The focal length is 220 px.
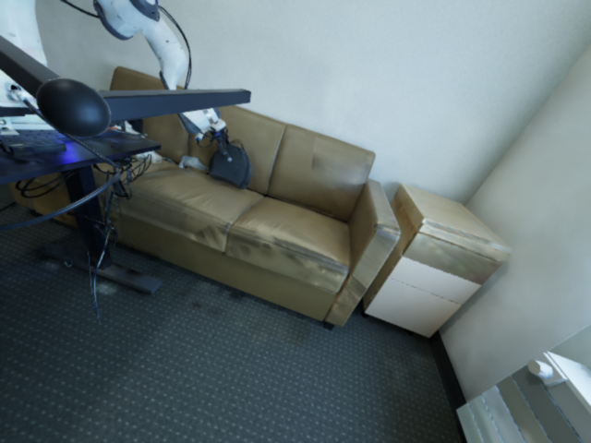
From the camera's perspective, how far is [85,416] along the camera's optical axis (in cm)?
71.4

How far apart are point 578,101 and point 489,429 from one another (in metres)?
1.398

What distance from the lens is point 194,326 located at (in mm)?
1046

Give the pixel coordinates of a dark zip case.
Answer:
(239, 162)

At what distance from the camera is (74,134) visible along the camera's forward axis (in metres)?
0.163

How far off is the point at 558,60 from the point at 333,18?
1116 millimetres

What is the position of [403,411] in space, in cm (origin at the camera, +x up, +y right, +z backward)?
(-84.7, 48.0, -98.4)

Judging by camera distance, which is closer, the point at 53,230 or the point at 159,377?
the point at 159,377

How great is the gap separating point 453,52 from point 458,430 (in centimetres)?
180.9

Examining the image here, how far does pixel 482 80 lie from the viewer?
116.1cm

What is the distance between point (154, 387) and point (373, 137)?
1.642 meters

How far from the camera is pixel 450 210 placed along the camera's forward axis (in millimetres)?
1196

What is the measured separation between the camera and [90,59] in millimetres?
1560

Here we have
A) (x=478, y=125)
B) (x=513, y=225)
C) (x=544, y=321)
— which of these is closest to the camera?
(x=544, y=321)

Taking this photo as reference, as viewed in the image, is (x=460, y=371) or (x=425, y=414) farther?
(x=460, y=371)

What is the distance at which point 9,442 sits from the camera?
0.634 metres

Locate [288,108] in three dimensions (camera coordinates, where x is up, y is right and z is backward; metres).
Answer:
(0.732, -0.045, -1.425)

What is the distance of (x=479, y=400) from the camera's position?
81.3 centimetres
